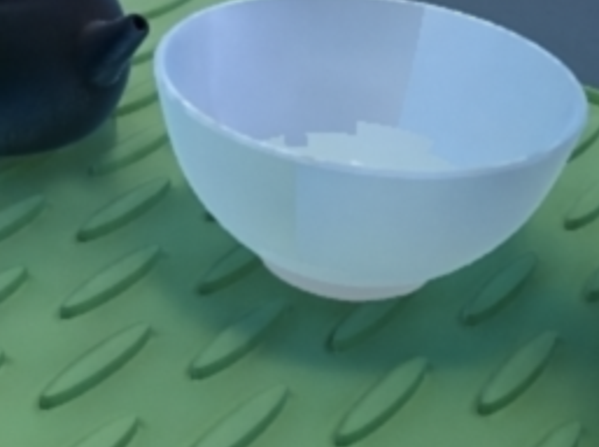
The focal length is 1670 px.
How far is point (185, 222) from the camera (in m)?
0.474
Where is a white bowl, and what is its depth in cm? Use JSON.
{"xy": [434, 124], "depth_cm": 47.8}
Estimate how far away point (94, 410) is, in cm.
39.1
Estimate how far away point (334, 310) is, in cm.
43.7
